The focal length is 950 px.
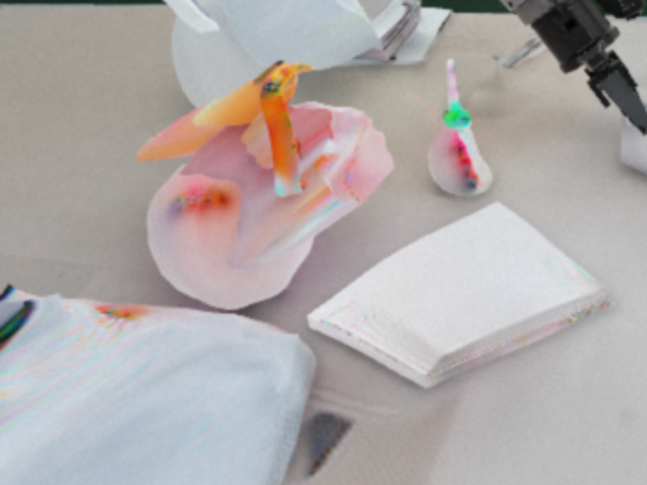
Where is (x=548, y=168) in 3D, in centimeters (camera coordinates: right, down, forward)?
(25.5, -8.4, 106.9)

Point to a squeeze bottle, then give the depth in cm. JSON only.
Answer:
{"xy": [454, 176], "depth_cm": 103.8}

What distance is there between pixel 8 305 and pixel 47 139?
1.716 feet

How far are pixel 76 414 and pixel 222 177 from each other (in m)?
0.27

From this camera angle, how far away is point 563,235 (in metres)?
0.98

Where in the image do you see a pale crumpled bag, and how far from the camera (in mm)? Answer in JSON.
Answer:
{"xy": [238, 11], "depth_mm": 1156}

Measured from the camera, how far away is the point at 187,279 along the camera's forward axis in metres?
0.94

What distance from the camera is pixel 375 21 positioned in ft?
4.33

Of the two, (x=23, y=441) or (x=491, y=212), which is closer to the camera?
(x=23, y=441)

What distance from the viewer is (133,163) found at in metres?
1.24

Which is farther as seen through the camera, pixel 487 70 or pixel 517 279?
pixel 487 70

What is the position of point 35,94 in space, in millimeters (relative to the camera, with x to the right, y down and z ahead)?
(-438, -226, 1452)

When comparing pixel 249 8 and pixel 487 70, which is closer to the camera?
pixel 249 8

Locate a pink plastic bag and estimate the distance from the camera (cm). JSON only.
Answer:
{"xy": [198, 220], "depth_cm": 91.6}

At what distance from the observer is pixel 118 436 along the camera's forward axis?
78.2 centimetres

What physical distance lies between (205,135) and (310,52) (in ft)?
0.73

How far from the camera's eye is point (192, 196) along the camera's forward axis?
0.94 meters

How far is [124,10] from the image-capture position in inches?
65.14

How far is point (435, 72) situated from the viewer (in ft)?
4.21

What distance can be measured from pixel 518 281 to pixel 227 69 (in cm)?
50.7
